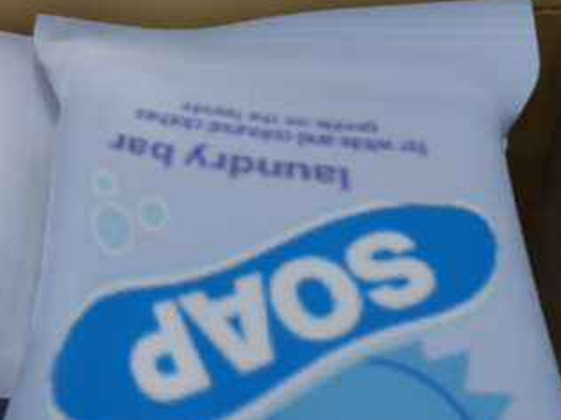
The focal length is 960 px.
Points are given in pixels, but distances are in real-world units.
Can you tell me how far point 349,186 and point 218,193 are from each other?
0.71 inches

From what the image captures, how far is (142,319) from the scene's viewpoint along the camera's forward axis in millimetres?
112

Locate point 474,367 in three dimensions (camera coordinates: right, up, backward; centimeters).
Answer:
(2.3, -1.9, -11.5)

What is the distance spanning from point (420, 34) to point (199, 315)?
0.255ft

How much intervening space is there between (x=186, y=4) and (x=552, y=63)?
0.070 m

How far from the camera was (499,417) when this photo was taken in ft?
0.365

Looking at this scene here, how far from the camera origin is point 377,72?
0.159m

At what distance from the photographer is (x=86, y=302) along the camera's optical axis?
111 mm

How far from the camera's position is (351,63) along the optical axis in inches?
6.43

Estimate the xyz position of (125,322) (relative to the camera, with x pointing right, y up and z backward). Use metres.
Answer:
(-0.018, -0.013, -0.111)

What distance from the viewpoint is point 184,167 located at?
131mm

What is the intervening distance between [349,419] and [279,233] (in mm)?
27

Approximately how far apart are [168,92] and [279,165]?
0.072 ft

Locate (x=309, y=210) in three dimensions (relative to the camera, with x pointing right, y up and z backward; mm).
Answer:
(4, 0, -129)

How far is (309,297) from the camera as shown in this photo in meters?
0.119

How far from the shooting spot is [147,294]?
115 mm

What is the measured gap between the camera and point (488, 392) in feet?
0.372

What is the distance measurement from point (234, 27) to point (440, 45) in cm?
3.7
